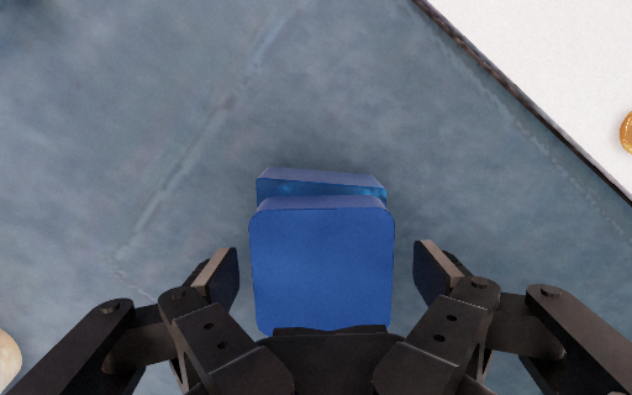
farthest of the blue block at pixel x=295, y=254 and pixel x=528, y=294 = the blue block at pixel x=295, y=254
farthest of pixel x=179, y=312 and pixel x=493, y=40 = pixel x=493, y=40
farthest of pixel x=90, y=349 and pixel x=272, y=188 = pixel x=272, y=188
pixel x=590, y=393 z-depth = 0.071 m
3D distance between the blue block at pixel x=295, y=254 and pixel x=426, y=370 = 0.083 m
